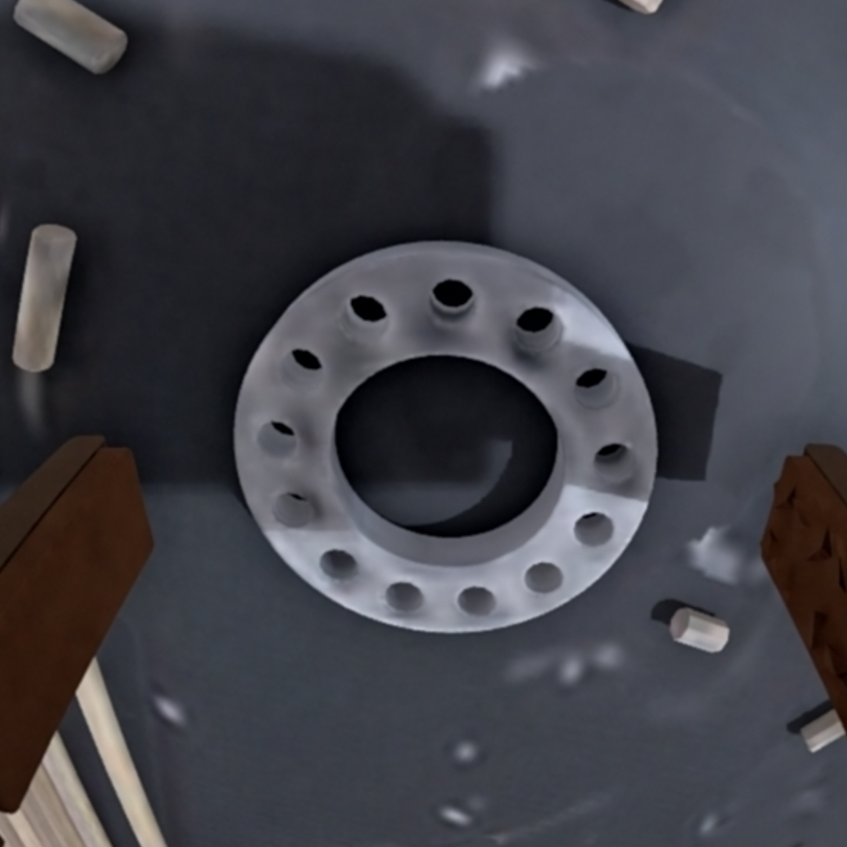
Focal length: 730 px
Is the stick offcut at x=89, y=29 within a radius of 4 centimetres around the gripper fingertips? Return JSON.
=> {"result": false}
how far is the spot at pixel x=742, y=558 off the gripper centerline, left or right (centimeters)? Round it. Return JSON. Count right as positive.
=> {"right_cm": 4}
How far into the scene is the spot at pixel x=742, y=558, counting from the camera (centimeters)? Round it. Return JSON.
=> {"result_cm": 9}
